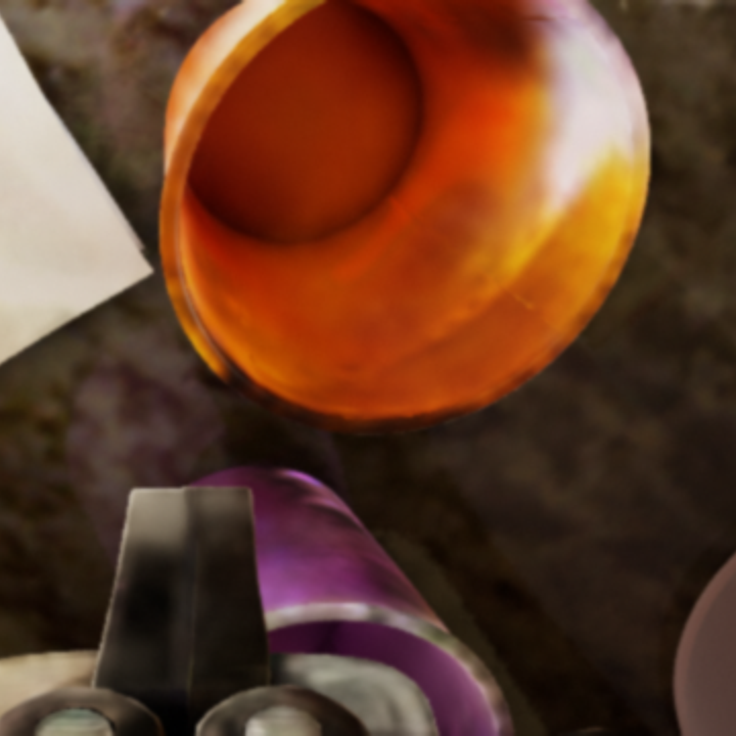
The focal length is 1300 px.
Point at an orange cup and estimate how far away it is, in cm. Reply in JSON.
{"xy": [471, 221], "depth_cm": 26.1}
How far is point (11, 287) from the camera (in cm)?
28.7
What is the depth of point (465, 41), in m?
0.251
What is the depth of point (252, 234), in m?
0.291
